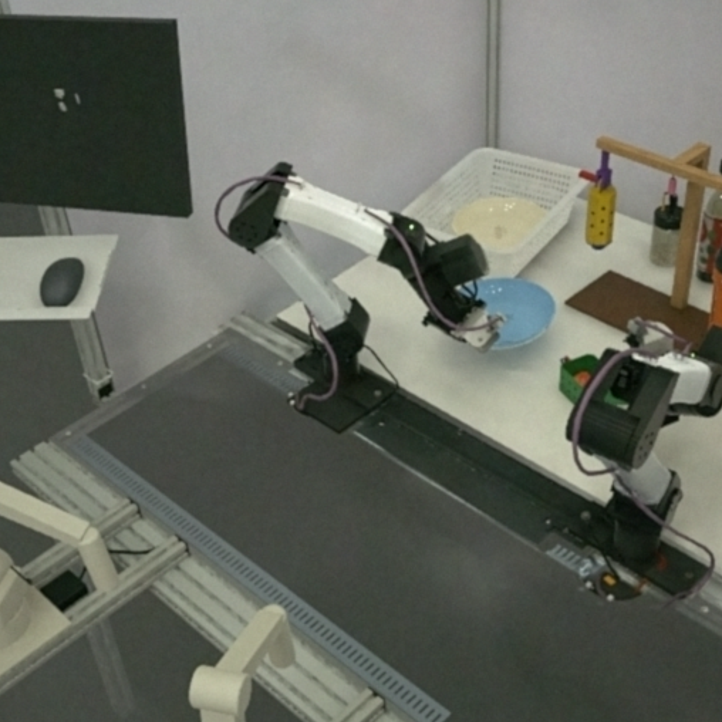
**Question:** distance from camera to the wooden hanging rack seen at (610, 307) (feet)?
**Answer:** 6.8 ft

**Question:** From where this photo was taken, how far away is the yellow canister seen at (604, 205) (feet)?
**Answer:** 6.4 ft

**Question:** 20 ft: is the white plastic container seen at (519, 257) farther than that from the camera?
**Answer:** no

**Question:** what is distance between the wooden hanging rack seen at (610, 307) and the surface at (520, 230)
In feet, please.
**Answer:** 1.0 ft

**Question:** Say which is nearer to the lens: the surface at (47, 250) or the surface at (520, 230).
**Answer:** the surface at (47, 250)

